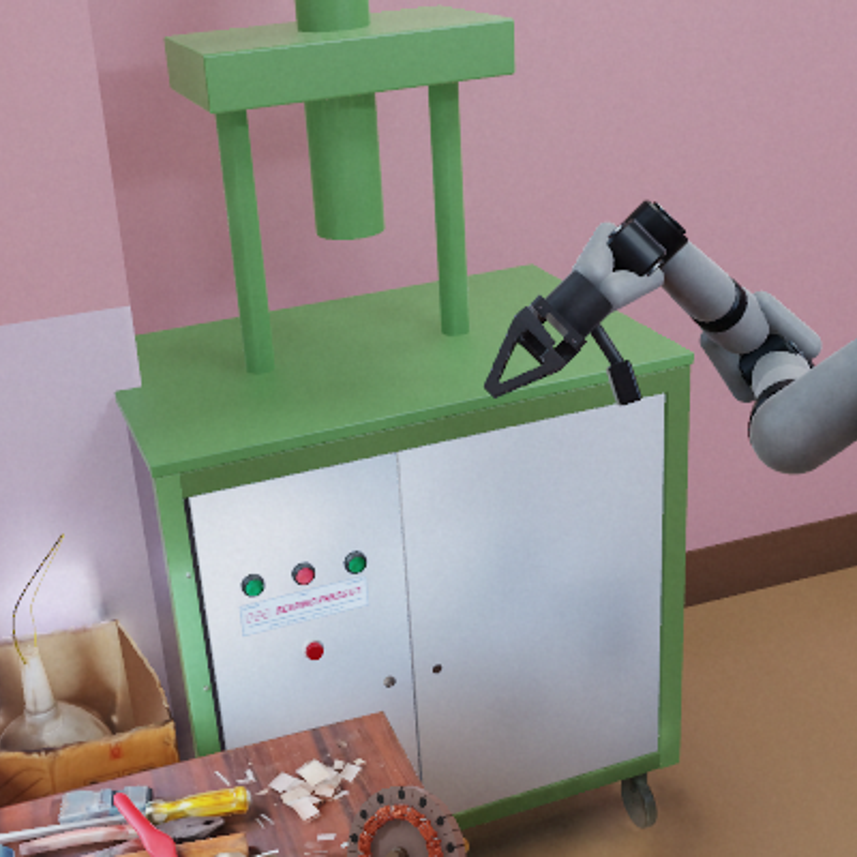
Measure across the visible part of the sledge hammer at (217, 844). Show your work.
Actual size ≈ 7.5 cm
Opposite edges: (175, 844), (247, 844)
Apparent size = 247 − 175 = 72 px
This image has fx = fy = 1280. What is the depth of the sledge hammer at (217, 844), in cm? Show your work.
Depth = focal length × actual size / apparent size = 1280 × 7.5 / 72 = 133.3 cm
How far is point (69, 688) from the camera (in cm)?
214.4
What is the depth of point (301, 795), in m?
1.395
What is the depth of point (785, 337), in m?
1.484
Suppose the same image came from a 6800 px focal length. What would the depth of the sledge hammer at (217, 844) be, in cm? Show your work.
Depth = focal length × actual size / apparent size = 6800 × 7.5 / 72 = 708.3 cm
